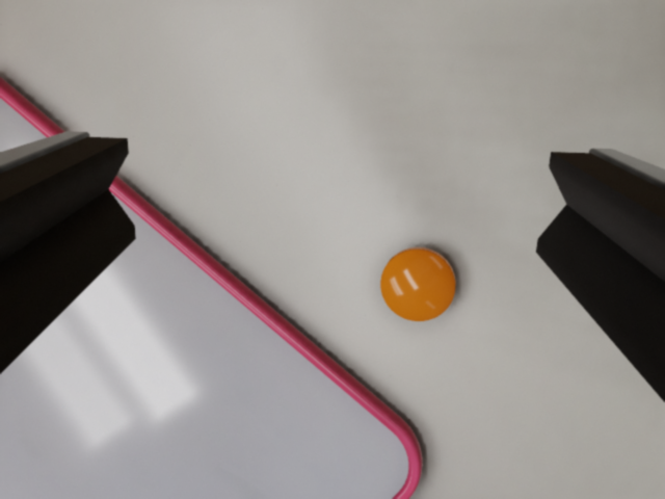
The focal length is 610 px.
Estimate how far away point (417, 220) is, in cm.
24.8
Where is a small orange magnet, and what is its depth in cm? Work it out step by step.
Position in the image: (420, 295)
Opposite edges: (380, 284), (454, 284)
Span in pixels = 454 - 380 = 74 px
True span: about 3.0 cm
Distance = focal length * true span / span in pixels = 610 * 3.0 / 74 = 24.7 cm
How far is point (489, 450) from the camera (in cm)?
26.0
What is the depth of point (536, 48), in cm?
22.6
